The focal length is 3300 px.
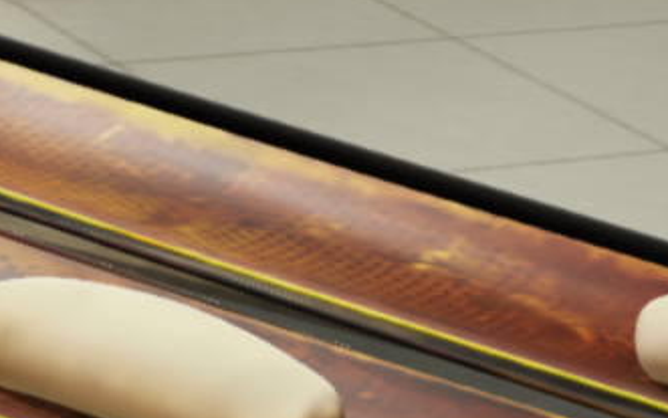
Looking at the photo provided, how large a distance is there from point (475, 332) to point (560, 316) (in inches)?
1.26

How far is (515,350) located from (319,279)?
0.059 meters

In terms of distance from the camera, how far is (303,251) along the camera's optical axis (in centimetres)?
85.0

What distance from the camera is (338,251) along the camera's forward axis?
853 mm

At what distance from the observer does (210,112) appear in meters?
0.934

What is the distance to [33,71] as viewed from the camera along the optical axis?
0.931 meters

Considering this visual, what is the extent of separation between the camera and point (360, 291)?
0.824 meters

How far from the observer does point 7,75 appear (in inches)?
36.57

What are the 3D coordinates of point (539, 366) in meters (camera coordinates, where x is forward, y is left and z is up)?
(0.778, -0.049, -0.037)

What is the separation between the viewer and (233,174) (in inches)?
34.96

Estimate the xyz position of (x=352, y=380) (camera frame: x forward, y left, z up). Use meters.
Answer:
(0.768, -0.004, -0.040)

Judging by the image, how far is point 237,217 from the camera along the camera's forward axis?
0.866m

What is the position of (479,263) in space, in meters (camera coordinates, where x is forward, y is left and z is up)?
(0.853, -0.038, -0.014)

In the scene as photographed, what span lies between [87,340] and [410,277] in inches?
5.33

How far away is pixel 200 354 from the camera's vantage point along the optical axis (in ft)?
2.370

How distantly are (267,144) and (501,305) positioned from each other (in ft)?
0.393
